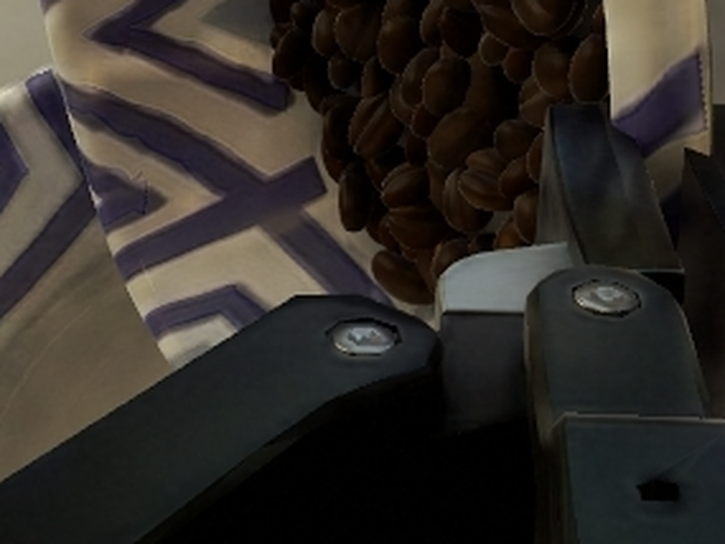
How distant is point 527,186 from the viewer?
0.221 metres

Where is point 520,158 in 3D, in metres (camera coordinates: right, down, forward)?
(0.021, -0.015, 0.223)

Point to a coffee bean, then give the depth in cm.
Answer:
(517, 19), 21.5 cm

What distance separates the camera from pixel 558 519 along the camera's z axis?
0.315ft

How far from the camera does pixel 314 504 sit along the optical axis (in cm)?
13.0

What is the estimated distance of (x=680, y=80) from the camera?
15.3 centimetres

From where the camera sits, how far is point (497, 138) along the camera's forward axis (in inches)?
8.88

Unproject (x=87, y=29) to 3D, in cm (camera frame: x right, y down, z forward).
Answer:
(-4.3, -3.8, 26.7)

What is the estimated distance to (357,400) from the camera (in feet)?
0.373

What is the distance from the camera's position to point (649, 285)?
127mm

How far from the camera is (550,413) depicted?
0.363ft
